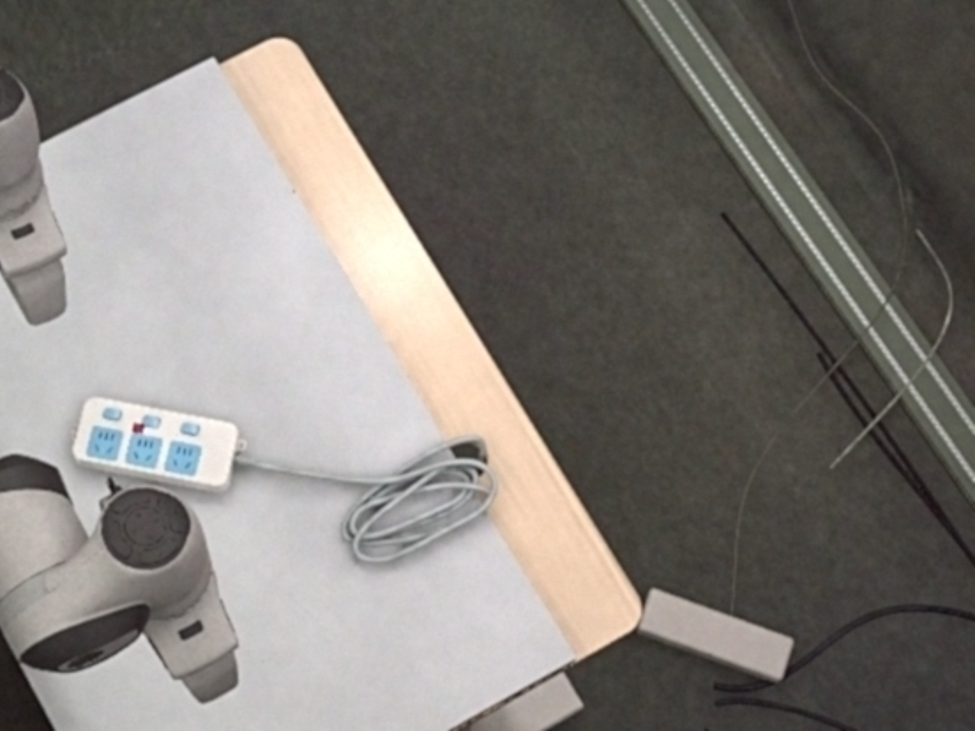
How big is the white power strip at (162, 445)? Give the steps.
Physical size ≈ 18.8 cm
Edges: (74, 428), (248, 462)
Size in pixels = √((248 − 74)² + (462 − 428)²) = 177 px
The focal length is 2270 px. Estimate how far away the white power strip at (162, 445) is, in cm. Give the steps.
Depth = focal length × physical size / size in pixels = 2270 × 18.8 / 177 = 241.1 cm
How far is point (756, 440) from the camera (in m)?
3.118
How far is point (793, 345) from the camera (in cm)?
316.8
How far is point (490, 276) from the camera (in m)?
3.195
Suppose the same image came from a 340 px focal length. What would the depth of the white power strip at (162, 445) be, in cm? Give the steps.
Depth = focal length × physical size / size in pixels = 340 × 18.8 / 177 = 36.1 cm
